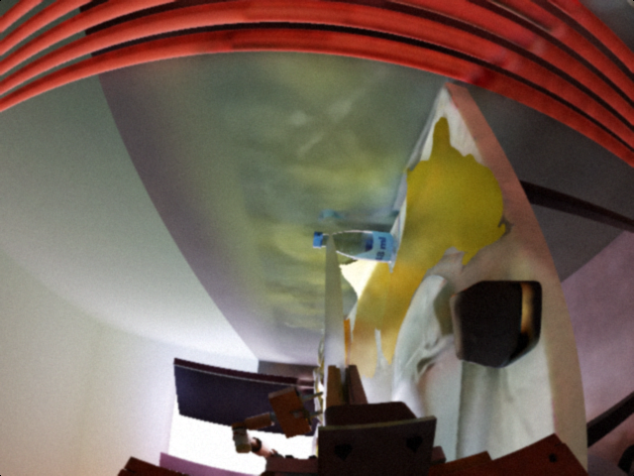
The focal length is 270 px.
Can you tell how far the point at 440,367 is from the camera? A rough figure will do. Write numbers in words. twenty-four centimetres
More than 90 centimetres between the camera and the water bottle at 383,242? nope
Along the optical axis, what's the offset from the black case at 498,315 to the red poles at 175,18? A rough figure will do. Write numbers in words. five centimetres
i need the depth for the point at 525,32
A rough figure will do. Write numbers in words. eighteen centimetres
Find the distance between the point at 455,401 and the camera. A rough figure will do. Write numbers in words. twenty-one centimetres
camera to the point at 532,44 distance pls
A rough figure will do. Write numbers in words. nineteen centimetres
